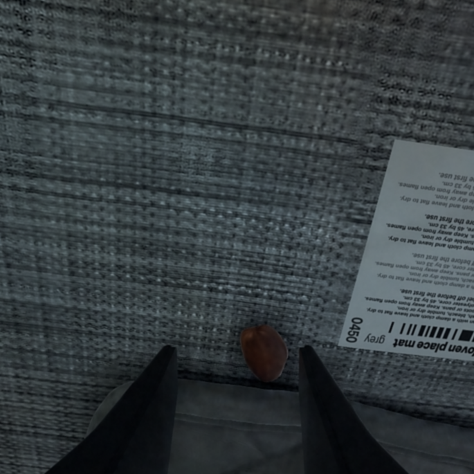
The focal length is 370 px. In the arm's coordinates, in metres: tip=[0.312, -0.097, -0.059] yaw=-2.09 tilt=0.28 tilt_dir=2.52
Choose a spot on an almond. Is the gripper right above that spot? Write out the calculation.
Almond: pixel (261, 348)
Spot straight below the gripper: (243, 311)
Error right in the picture ≈ 0.005 m
Error up in the picture ≈ -0.005 m
Picture right, in the arm's axes = (cos(yaw), sin(yaw)) = (cos(-2.09), sin(-2.09)) = (-0.496, -0.868)
Picture up, in the arm's axes = (-sin(yaw), cos(yaw)) = (0.868, -0.496)
Move = error right × picture right + error up × picture up = 0.005 × (-0.496, -0.868) + (-0.005) × (0.868, -0.496) = (-0.007, -0.002) m
Goal = tip + move = (0.312, -0.097) + (-0.007, -0.002) = (0.305, -0.099) m
Distance to move = √((-0.007)² + (-0.002)²) = 0.007 m
Lined up (within 0.02 m)? 0.007 < 0.02, so yes
